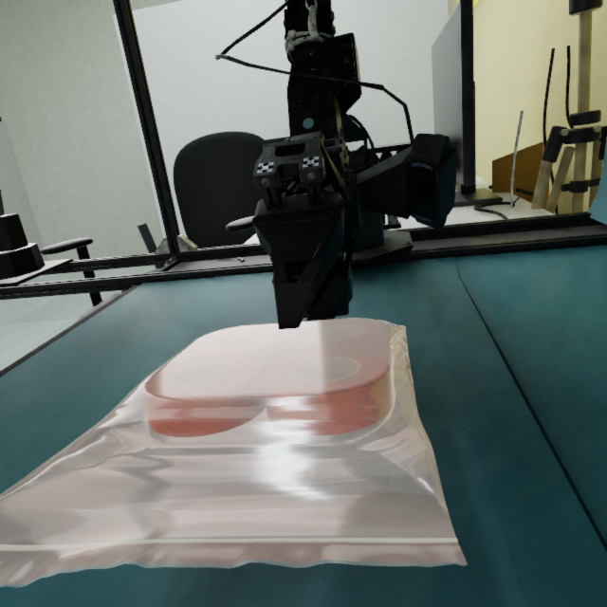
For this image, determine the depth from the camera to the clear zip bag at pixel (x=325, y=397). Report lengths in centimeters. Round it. about 19 centimeters
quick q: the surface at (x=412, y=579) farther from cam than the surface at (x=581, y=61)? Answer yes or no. no
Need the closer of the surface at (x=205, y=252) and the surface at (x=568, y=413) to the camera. the surface at (x=568, y=413)
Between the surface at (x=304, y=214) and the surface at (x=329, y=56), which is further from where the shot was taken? the surface at (x=329, y=56)
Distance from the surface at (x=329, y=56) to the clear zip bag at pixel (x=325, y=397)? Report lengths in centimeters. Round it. about 36 centimeters
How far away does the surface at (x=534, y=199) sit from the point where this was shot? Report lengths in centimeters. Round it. about 92 centimeters
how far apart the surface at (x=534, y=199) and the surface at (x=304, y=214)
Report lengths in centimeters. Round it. about 77 centimeters
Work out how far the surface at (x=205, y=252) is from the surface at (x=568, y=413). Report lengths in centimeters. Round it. about 70 centimeters
